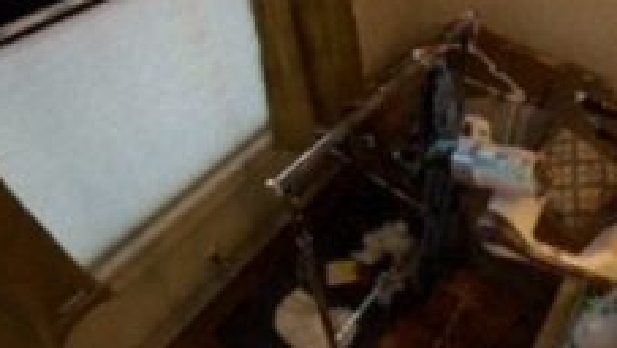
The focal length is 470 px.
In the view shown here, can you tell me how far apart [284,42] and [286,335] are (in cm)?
110.7

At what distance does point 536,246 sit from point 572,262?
0.070 metres

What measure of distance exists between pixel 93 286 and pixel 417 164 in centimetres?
137.0

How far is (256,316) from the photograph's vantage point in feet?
6.856

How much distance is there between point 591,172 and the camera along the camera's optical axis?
1943mm

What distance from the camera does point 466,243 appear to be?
4.668 ft

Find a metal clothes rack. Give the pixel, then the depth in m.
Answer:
(300,164), 0.948 m

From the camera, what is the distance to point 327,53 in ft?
6.274

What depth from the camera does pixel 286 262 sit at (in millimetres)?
2221

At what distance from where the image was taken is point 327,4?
73.54 inches

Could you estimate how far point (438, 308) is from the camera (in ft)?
7.907

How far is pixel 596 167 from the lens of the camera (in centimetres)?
193.7

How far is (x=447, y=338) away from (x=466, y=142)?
68.15 inches

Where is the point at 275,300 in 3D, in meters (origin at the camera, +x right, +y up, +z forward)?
(-0.087, -0.498, 2.117)

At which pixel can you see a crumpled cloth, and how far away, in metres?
[390,235], 2.122 metres

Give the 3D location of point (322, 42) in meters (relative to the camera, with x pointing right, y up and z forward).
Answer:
(0.076, 0.532, 1.876)
